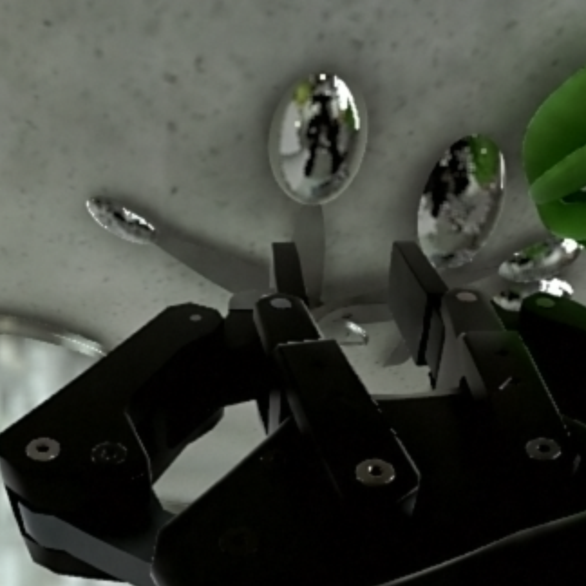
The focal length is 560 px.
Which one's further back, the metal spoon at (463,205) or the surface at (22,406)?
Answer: The surface at (22,406)
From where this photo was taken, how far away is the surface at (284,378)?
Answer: 97 mm
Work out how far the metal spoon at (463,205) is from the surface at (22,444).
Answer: 148 mm
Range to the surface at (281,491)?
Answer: 79 mm
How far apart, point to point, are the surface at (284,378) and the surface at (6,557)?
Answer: 177 mm
